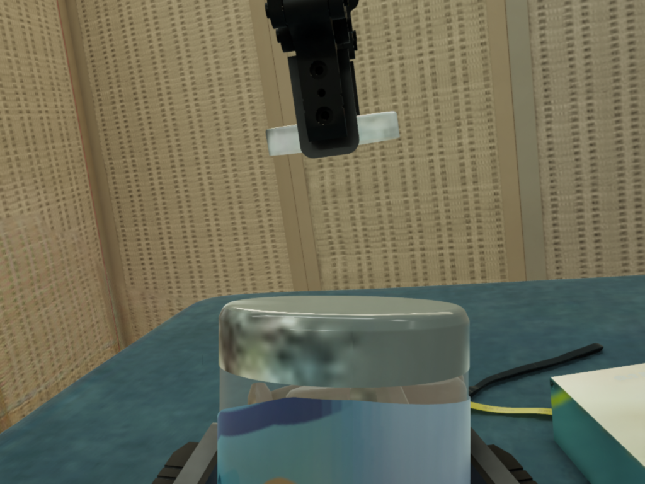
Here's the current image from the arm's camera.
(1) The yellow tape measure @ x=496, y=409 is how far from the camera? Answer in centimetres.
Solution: Around 49.5 centimetres
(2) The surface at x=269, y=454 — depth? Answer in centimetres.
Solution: Around 11.8 centimetres
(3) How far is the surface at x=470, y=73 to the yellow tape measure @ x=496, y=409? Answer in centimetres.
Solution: Around 74.3 centimetres
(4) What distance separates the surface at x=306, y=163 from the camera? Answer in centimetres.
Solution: Around 125.6 centimetres
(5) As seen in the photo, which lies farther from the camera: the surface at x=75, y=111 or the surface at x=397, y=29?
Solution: The surface at x=75, y=111
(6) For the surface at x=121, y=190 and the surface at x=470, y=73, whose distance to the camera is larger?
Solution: The surface at x=121, y=190
